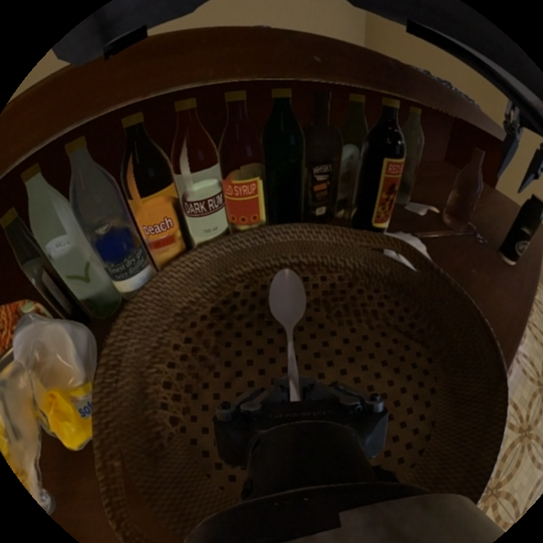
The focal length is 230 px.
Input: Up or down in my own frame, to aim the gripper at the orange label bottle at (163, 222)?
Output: up
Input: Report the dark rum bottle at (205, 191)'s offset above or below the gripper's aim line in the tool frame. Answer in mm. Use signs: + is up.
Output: +228
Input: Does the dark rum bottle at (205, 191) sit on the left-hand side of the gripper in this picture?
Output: Yes.
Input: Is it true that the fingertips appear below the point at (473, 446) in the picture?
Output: No.
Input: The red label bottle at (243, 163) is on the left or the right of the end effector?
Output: left
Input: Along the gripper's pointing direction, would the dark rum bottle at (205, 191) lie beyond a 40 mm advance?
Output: Yes.
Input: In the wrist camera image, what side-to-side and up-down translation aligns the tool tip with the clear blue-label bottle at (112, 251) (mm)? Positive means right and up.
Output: (-246, +140)
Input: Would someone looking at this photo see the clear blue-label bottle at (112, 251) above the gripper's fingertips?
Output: Yes.
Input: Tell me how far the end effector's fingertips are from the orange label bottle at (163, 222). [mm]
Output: 262
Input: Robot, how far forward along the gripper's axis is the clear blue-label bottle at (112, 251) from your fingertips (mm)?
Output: 24
